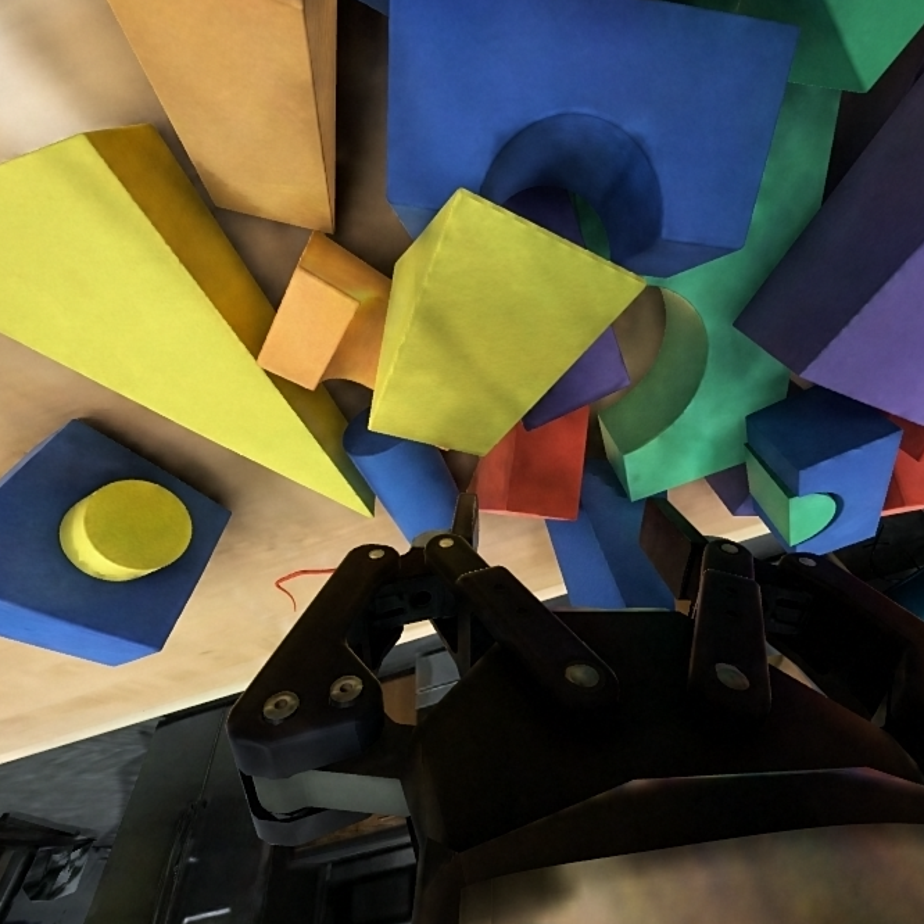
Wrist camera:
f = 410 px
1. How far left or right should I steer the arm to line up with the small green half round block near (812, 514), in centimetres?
11.4 cm to the right
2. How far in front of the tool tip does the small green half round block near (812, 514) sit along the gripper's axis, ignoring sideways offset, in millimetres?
9 mm
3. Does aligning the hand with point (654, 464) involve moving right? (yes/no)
yes
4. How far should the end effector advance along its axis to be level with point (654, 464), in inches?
1.4 in
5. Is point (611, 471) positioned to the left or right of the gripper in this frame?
right
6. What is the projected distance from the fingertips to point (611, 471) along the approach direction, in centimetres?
7.1 cm
